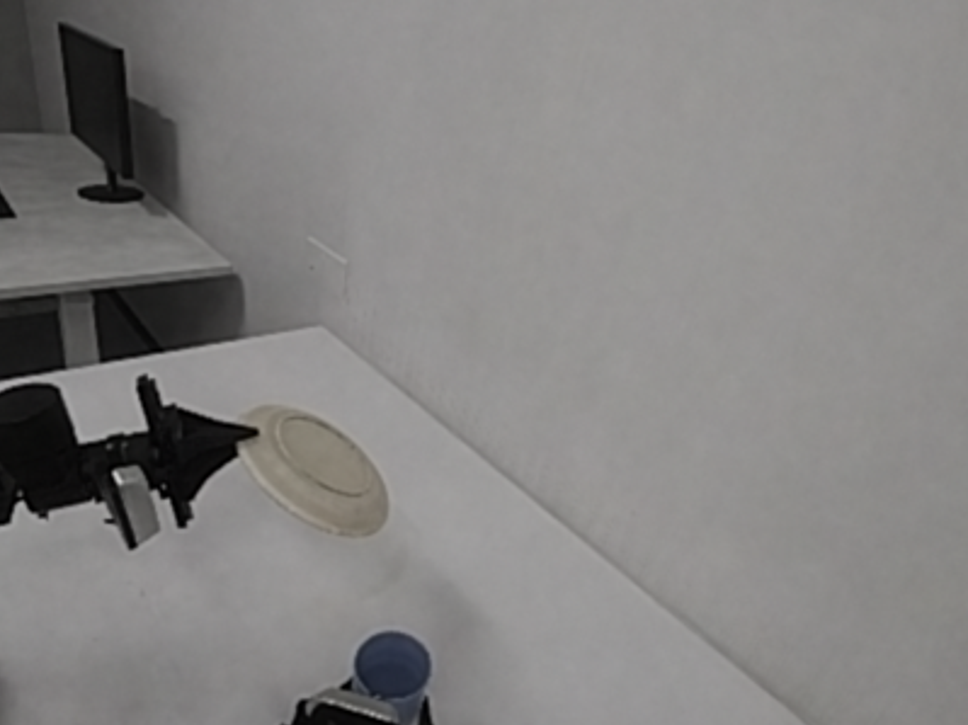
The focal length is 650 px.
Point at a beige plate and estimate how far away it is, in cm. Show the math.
Location: (311, 459)
Opposite edges: (249, 407), (375, 533)
Span in the image = √((375 - 249)² + (533 - 407)²) = 178 px
True span ≈ 19.0 cm
Depth = focal length × true span / span in the image = 650 × 19.0 / 178 = 69.4 cm
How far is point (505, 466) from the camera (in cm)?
113.7
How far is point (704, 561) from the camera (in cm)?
86.4
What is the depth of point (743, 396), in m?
0.78
